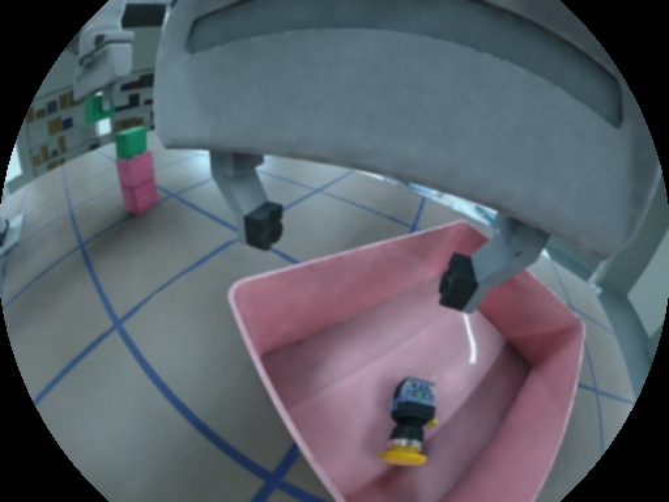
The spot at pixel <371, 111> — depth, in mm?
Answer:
approx. 49 mm
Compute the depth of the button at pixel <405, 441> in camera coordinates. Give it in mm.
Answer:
approx. 129 mm
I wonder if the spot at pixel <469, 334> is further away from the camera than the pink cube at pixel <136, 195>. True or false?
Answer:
false
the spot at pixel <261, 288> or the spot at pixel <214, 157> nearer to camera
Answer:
the spot at pixel <214, 157>
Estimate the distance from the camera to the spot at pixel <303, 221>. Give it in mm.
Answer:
approx. 418 mm
